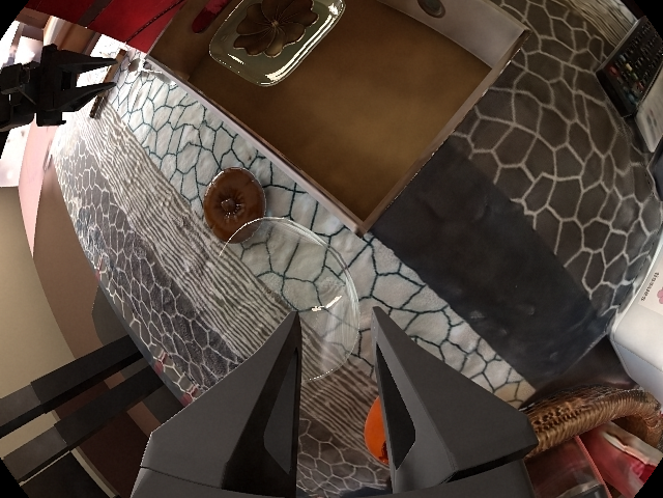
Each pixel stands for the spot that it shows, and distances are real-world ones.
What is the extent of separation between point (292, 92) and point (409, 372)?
21.5 cm

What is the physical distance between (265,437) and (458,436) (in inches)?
2.74

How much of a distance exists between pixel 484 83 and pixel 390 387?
0.502ft

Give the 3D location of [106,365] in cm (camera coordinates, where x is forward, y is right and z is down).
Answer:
(41.0, -49.9, 25.8)

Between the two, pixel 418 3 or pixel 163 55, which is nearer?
pixel 418 3

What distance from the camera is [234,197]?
21.7cm

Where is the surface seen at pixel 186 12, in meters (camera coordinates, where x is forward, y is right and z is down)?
(0.152, -0.131, -0.213)

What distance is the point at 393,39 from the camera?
0.549ft

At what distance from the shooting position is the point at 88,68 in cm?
18.3

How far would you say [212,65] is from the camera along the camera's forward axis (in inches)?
8.22

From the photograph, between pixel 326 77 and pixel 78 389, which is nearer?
pixel 326 77

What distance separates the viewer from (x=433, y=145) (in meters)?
0.123

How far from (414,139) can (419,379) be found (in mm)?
169

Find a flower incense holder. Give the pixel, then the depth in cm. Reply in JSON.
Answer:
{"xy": [257, 38], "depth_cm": 18.5}

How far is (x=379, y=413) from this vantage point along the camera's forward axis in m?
0.179

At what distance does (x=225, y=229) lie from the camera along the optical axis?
8.71 inches

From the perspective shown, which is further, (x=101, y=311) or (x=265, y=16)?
(x=101, y=311)

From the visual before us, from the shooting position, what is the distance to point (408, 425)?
77 mm
